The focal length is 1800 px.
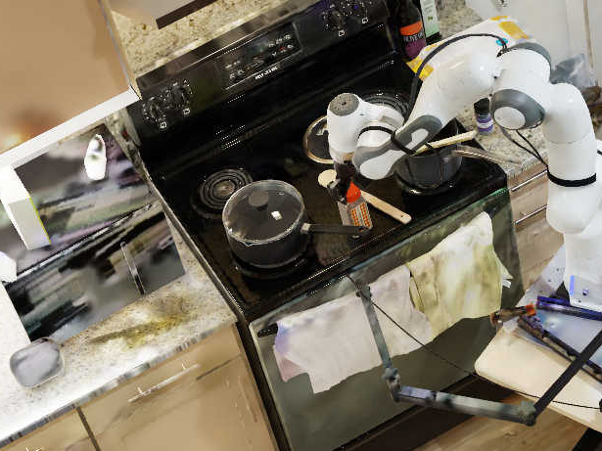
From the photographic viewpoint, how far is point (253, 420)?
187.58 inches

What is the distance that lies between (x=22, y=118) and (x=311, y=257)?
0.82m

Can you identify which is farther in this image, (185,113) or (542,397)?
(185,113)

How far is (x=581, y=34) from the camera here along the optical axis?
5.38 m

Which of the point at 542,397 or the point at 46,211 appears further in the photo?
the point at 46,211

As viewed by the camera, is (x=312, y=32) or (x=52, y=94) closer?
(x=52, y=94)

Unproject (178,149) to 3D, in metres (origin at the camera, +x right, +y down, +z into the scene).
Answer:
(-0.325, -0.203, 4.784)

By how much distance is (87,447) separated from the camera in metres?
4.56

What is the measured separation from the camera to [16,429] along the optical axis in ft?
14.34

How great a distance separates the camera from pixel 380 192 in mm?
4589

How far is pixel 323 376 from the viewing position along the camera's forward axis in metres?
4.59

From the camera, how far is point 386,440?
16.407 feet

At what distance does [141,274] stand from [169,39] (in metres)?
0.62

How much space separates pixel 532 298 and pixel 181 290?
88.4cm

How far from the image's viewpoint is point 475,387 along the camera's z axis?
16.560 ft

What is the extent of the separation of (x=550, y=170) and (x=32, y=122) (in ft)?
3.90

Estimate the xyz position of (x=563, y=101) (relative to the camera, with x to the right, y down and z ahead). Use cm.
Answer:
(56.7, -26.9, 389.5)
